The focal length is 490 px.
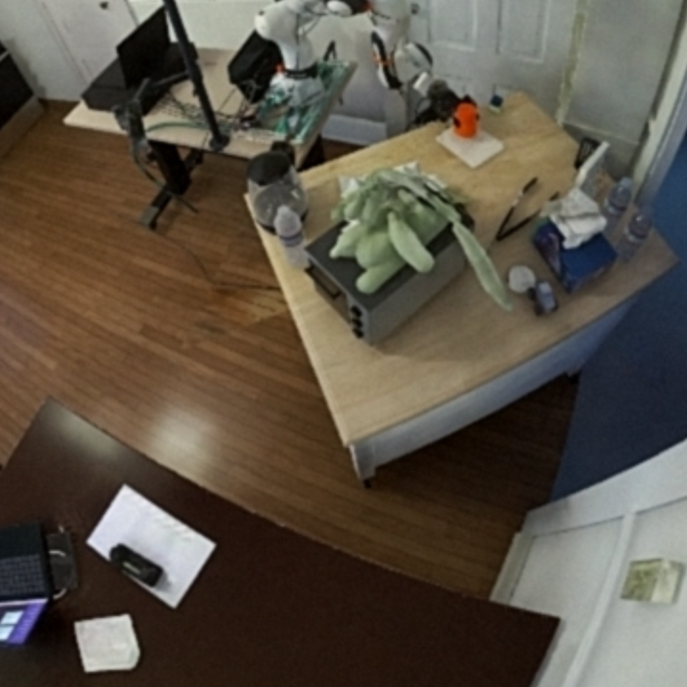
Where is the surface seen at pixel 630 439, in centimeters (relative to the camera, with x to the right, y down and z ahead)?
(122.1, 45.8, 182.3)

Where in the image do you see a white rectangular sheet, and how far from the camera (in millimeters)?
(127,508), 1144 millimeters

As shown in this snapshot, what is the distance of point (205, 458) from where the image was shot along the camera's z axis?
6.451 feet

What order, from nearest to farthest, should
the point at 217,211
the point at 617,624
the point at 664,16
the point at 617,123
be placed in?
the point at 617,624
the point at 664,16
the point at 617,123
the point at 217,211

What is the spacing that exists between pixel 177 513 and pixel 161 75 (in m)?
1.65

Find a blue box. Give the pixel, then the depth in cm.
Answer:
[569, 270], 109.2 cm

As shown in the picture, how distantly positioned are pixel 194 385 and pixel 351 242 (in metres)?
1.39

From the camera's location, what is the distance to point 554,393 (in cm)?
195.6

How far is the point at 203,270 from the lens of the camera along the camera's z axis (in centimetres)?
235.6

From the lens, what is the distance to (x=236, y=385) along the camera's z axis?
6.890 ft

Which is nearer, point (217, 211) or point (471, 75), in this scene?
point (471, 75)

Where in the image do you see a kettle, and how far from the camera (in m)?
[274,180], 1.097 m

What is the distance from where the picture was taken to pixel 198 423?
2.03 metres

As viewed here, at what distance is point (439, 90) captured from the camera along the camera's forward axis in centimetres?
135.2

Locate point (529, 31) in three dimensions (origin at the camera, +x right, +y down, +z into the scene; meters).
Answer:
(0.868, -1.256, 1.681)

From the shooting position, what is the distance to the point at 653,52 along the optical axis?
1.10 meters

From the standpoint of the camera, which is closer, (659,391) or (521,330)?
(521,330)

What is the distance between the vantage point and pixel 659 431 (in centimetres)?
181.5

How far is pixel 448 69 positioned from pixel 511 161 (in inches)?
39.94

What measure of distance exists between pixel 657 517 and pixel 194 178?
9.049 feet

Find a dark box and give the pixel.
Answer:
(393, 295)
